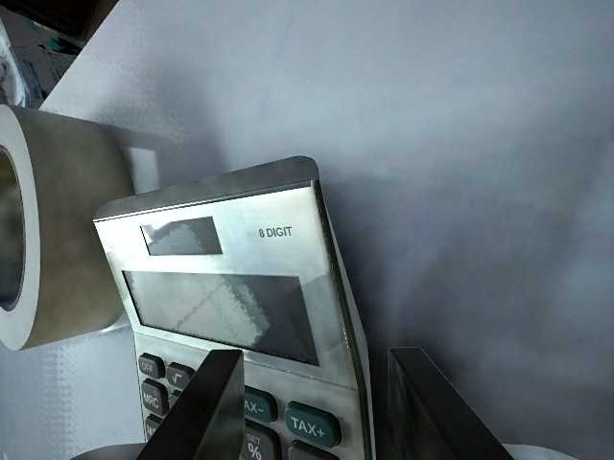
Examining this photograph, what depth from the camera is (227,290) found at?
3.33 inches

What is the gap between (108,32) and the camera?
15.6 centimetres

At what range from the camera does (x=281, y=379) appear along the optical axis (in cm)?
8.1

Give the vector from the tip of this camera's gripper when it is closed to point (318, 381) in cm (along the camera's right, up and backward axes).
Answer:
(0.1, 0.2, -0.1)

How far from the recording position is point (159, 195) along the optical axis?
0.302ft

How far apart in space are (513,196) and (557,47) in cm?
2.8

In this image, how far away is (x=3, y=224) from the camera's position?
0.587 feet

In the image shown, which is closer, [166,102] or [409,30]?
[409,30]

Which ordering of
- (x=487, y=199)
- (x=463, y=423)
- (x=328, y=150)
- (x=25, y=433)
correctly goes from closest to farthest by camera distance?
1. (x=463, y=423)
2. (x=487, y=199)
3. (x=328, y=150)
4. (x=25, y=433)

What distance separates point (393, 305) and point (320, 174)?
40mm

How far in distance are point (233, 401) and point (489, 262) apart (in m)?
0.059

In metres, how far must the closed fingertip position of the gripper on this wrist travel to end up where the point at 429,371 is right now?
0.027

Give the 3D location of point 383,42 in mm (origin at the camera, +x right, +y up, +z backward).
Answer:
(19, 46, -76)

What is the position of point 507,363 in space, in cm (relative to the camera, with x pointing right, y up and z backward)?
(4.1, -2.7, -6.4)

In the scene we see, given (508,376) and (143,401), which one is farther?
(143,401)

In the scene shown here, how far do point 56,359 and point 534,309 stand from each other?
0.285 m

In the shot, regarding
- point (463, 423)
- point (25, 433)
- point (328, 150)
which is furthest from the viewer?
point (25, 433)

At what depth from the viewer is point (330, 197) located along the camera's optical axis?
87 millimetres

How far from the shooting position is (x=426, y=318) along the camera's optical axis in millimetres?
73

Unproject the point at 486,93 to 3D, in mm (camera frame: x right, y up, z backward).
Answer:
(37, 28, -64)

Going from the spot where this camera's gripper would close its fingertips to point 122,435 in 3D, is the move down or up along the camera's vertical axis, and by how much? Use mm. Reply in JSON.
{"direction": "down", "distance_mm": 72}

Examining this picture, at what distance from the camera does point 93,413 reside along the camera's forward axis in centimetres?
18.8

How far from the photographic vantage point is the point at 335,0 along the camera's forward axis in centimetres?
8.3

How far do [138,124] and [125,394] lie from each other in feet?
0.448

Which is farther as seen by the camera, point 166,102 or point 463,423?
point 166,102

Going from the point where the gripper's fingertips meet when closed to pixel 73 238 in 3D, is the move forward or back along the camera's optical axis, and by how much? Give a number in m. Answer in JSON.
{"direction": "forward", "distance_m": 0.054}

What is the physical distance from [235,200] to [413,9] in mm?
60
